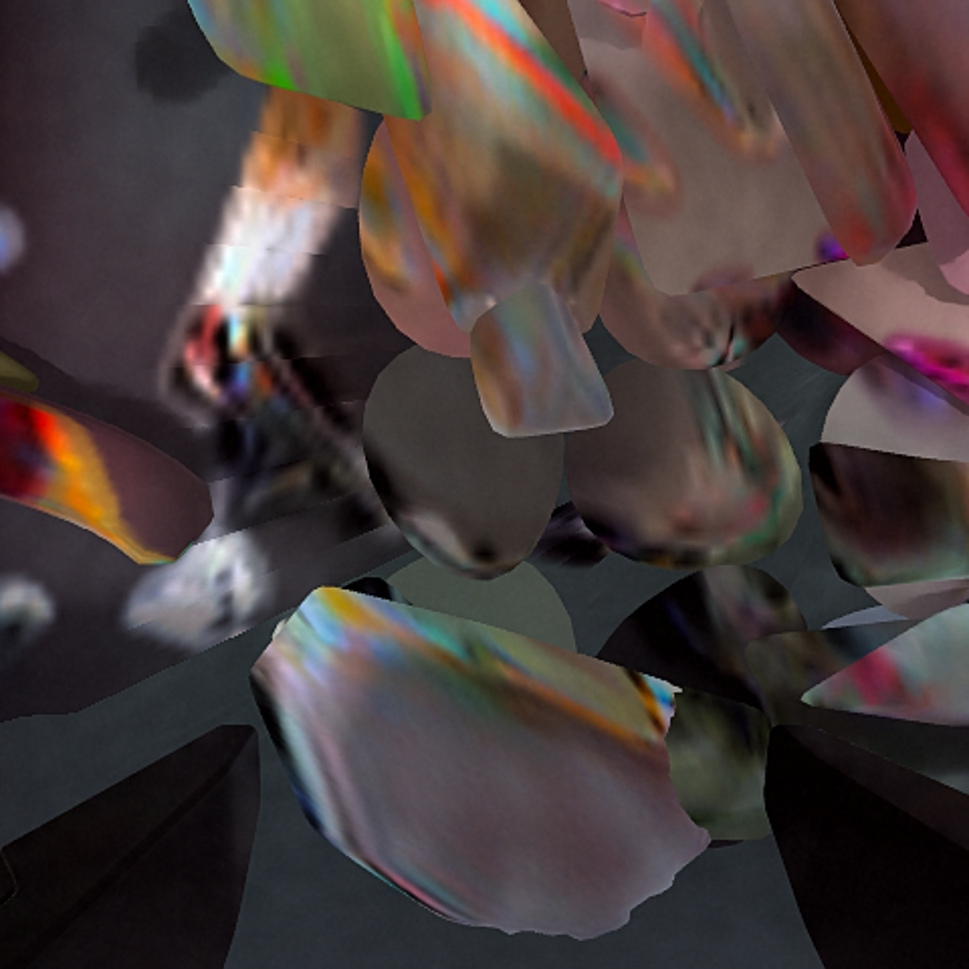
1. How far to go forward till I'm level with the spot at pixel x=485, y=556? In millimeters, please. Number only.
14
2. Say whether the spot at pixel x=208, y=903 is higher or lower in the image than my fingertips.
lower
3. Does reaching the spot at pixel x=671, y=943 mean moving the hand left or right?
right
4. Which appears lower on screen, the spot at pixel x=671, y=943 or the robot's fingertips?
the spot at pixel x=671, y=943
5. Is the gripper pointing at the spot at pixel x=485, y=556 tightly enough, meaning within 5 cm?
yes
